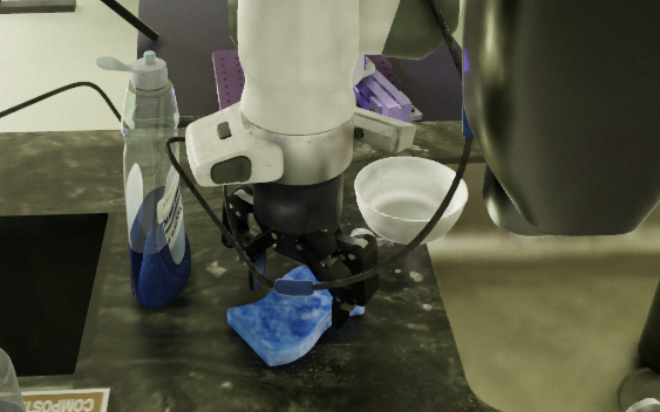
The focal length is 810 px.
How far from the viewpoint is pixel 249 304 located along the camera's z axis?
748 millimetres

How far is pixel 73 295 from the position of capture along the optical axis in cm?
106.5

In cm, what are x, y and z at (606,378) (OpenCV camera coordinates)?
(30.7, 19.2, 91.8)

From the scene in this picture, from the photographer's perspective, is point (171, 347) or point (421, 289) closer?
point (171, 347)

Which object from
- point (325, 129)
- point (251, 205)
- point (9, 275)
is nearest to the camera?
point (325, 129)

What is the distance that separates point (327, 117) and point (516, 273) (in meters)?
0.536

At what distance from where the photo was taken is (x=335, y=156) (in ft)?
2.000

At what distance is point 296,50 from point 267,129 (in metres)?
0.070

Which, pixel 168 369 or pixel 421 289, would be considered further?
pixel 421 289

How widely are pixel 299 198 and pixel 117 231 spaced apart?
0.308 m

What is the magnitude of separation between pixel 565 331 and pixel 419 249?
24.3 centimetres

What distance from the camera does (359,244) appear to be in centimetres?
66.1

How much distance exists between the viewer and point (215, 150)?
0.601 metres

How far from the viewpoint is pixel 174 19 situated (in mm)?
1578

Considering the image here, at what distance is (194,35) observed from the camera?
152.0 centimetres

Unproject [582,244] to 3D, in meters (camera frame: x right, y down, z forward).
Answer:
(0.330, 0.050, 1.078)

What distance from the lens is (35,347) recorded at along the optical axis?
3.650 ft
